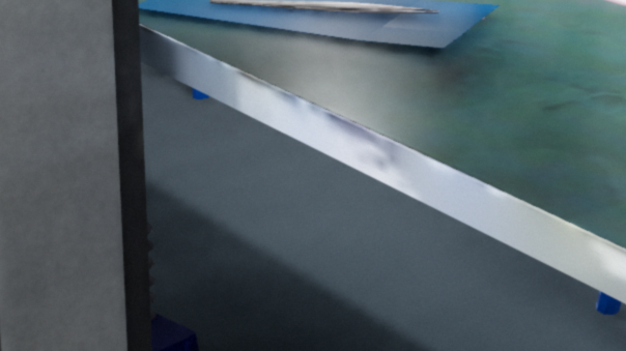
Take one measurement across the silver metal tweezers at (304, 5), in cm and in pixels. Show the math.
Actual size ≈ 13.0 cm
Edge pixels: (209, 1), (436, 11)
Size in the image = √((436 − 209)² + (11 − 1)²) = 227 px
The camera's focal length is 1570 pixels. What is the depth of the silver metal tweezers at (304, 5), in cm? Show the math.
Depth = focal length × actual size ÷ size in the image = 1570 × 13.0 ÷ 227 = 89.9 cm
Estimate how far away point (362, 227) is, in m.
2.35
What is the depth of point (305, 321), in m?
2.06
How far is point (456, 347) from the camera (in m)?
2.00
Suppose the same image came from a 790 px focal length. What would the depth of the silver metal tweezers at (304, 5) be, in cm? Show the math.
Depth = focal length × actual size ÷ size in the image = 790 × 13.0 ÷ 227 = 45.2 cm
